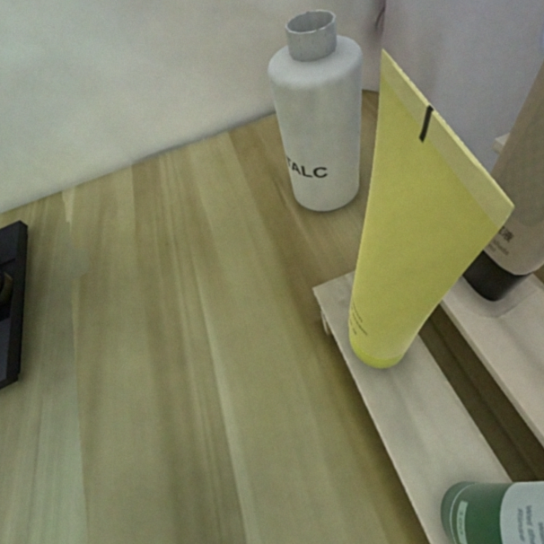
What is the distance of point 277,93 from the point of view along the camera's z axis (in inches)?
8.46

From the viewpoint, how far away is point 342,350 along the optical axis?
18.5 centimetres

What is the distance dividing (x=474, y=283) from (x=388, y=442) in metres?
0.095

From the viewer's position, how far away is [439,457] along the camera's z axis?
145mm

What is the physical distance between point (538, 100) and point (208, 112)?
1.264 feet

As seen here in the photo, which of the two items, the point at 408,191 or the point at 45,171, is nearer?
the point at 408,191

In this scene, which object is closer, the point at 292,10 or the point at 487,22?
the point at 487,22

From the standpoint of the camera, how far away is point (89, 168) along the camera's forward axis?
0.415 meters

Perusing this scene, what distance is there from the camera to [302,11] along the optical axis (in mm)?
329

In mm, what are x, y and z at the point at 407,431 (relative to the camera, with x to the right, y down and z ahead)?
(74, 87, 155)

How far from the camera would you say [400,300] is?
9.3 cm

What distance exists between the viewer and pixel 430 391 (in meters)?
0.161

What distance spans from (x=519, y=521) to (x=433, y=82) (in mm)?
346

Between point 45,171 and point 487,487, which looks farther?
point 45,171

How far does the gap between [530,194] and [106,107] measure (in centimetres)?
42.1

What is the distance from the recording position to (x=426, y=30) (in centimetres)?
26.9

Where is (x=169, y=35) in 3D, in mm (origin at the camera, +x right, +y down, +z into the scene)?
(-106, -250, 324)
